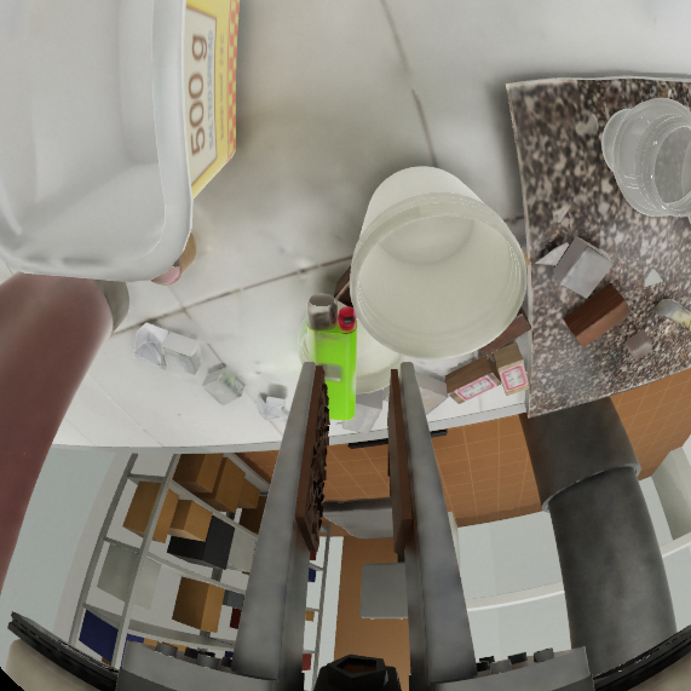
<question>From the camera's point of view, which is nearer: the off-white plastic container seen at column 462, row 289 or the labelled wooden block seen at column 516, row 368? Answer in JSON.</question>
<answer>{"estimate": "off-white plastic container"}</answer>
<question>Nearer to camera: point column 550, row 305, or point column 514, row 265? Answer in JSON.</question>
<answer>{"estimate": "point column 514, row 265"}</answer>
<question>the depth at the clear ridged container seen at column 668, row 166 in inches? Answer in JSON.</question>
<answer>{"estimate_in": 3.3}</answer>
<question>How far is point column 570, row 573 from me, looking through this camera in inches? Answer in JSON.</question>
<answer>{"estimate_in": 11.5}</answer>
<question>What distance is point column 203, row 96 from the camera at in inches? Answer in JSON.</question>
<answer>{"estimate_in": 3.0}</answer>
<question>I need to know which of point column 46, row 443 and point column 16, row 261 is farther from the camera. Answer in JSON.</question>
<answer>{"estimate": "point column 46, row 443"}</answer>
